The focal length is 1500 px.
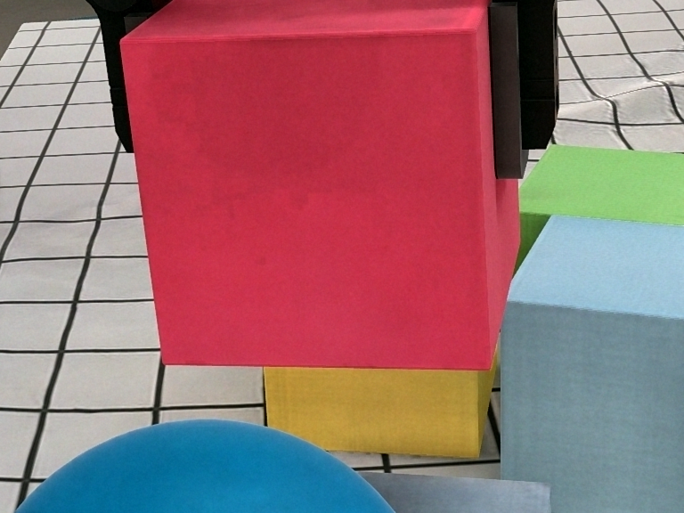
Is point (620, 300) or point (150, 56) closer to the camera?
point (150, 56)

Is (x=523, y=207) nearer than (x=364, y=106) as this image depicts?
No

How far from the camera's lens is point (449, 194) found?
29.1cm

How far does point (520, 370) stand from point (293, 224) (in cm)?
16.0

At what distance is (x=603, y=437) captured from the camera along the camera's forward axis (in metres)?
0.44

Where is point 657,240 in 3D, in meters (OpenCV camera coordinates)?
(0.099, -0.005, 0.471)

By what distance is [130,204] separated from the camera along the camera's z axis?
0.72 meters

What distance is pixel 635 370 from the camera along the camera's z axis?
430 mm

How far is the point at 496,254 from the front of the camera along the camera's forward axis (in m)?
0.31

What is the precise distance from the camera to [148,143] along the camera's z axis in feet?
0.98

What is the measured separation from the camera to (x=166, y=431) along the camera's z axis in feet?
0.62

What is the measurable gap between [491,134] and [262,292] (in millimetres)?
57

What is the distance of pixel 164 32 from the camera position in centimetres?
29.5

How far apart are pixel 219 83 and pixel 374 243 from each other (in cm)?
4.4

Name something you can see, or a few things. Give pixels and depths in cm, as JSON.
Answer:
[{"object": "pink cube", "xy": [256, 249], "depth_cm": 30.4}]

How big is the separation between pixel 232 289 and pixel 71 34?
2.528 feet

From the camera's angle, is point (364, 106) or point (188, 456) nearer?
point (188, 456)

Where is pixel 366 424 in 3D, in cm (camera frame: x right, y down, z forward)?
(0.8, 5.5, 49.2)
